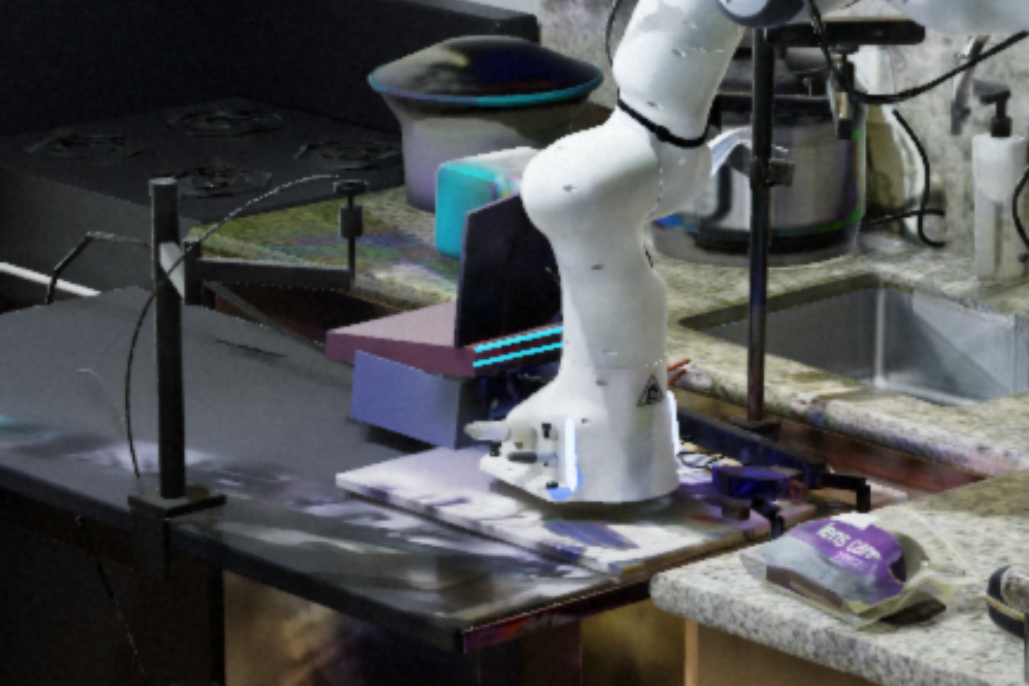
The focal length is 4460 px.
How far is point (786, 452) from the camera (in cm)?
478.4
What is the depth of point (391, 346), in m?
4.963
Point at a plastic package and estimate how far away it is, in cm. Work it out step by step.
Location: (829, 561)
Endpoints: (773, 586), (964, 555)
Size in the image = √((964 − 773)² + (586 − 555)²) = 193 px
Physical size ≈ 19.0 cm
Distance from the camera = focal length × physical size ÷ size in the image = 4460 × 19.0 ÷ 193 = 439.1 cm
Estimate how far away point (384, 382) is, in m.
4.968
